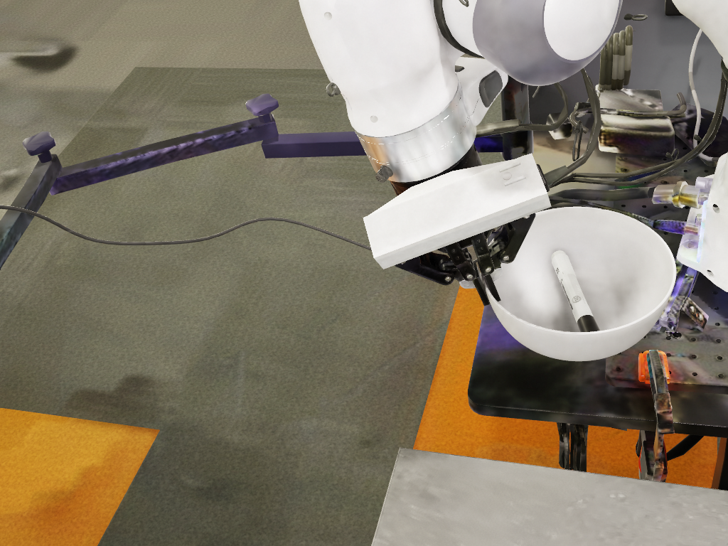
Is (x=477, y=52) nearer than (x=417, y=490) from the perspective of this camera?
Yes

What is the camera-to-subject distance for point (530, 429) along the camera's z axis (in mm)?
2031

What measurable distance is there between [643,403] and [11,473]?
5.403 feet

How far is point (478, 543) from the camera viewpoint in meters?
0.740

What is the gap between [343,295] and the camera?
2.444m

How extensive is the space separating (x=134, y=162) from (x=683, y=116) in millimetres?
713

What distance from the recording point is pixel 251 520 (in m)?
1.959

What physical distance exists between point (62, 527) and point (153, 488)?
205mm

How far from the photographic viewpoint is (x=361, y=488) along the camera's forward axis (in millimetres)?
1980

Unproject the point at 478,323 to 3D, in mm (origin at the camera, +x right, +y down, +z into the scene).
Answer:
(281, 124, 2294)

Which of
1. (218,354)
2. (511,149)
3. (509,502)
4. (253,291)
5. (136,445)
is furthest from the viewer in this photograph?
(253,291)

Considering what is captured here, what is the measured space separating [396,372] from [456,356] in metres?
0.147

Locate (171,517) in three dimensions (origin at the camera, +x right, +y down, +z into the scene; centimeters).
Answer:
(-40.9, 52.0, 199.5)

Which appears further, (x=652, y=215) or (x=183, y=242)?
(x=652, y=215)

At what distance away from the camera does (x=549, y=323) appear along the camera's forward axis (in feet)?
2.885

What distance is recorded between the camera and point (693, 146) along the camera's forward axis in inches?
48.49

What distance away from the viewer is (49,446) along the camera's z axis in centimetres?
219.6
